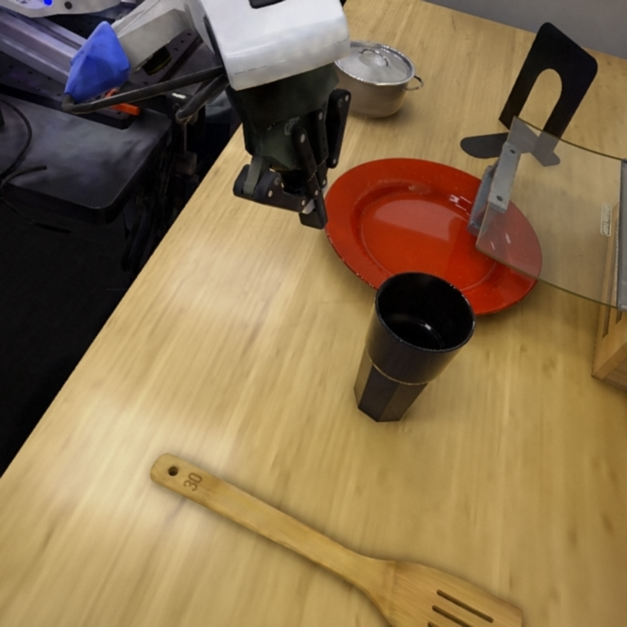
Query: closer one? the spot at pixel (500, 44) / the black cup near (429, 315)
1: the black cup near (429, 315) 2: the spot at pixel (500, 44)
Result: 1
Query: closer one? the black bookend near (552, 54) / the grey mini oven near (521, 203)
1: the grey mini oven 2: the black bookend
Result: 1
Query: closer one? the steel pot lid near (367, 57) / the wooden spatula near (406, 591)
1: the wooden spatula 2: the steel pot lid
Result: 1
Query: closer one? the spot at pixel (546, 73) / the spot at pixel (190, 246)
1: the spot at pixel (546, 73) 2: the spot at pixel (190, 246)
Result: 2
